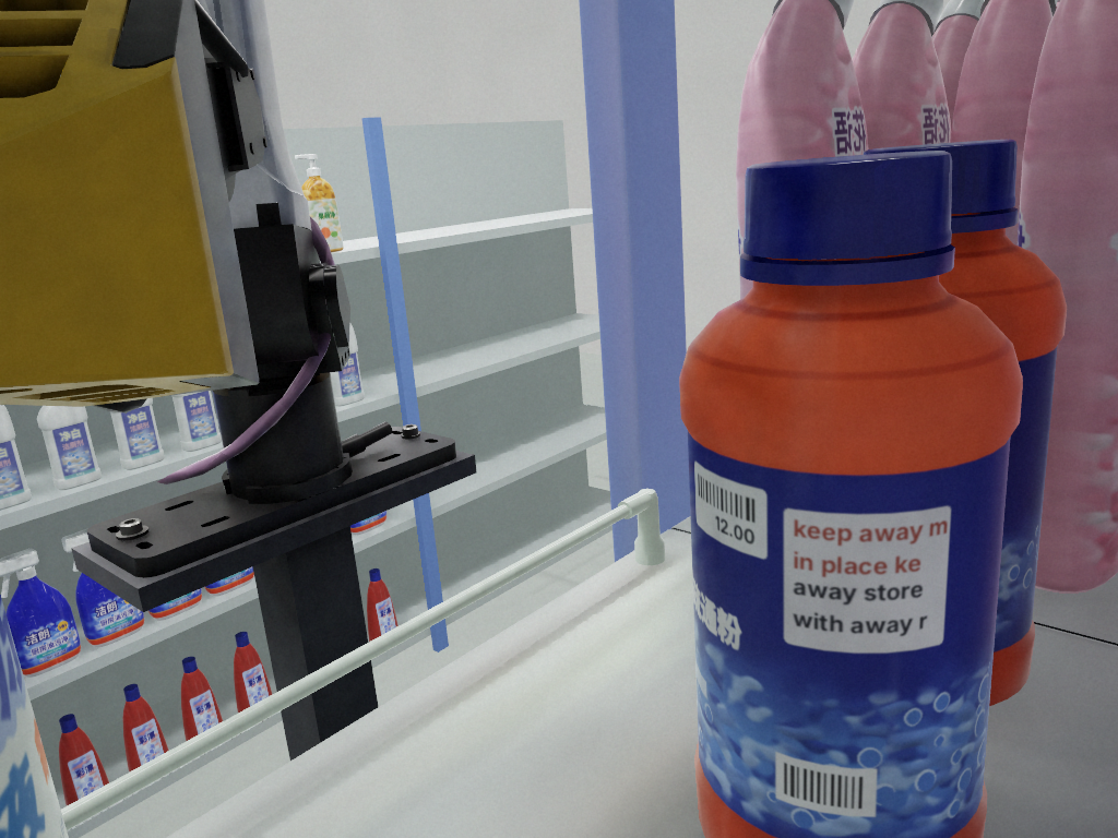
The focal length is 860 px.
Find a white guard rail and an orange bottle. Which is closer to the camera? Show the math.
White guard rail: pixel (125, 786), depth ≈ 21.6 cm
Orange bottle: pixel (882, 489), depth ≈ 16.3 cm
Compare the depths: 16.3 < 21.6
Closer: orange bottle
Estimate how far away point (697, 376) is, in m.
0.183
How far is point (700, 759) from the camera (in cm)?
22.0
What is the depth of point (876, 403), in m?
0.158
